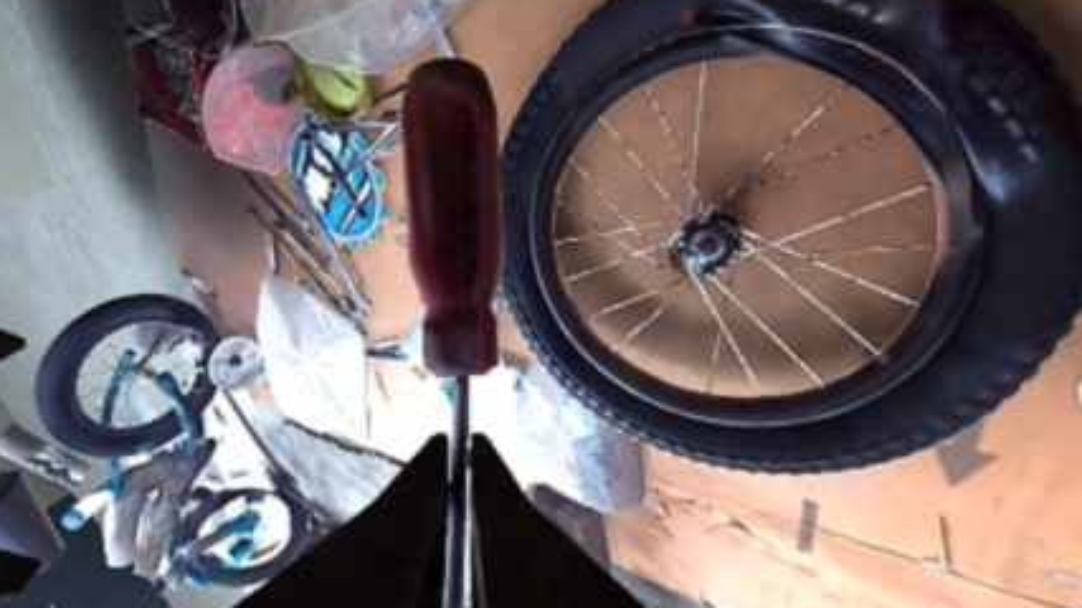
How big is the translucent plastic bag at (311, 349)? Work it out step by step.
True span ≈ 29.3 cm
Opposite edges: (309, 286), (315, 430)
Span in pixels = √((315 − 309)² + (430 − 286)²) = 144 px
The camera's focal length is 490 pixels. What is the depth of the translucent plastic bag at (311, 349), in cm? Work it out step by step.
Depth = focal length × true span / span in pixels = 490 × 29.3 / 144 = 99.7 cm
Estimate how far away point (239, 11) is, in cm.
60.5
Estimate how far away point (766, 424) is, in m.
0.422
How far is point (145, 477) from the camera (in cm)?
117.4
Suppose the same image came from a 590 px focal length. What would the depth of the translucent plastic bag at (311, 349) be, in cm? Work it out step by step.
Depth = focal length × true span / span in pixels = 590 × 29.3 / 144 = 120.0 cm
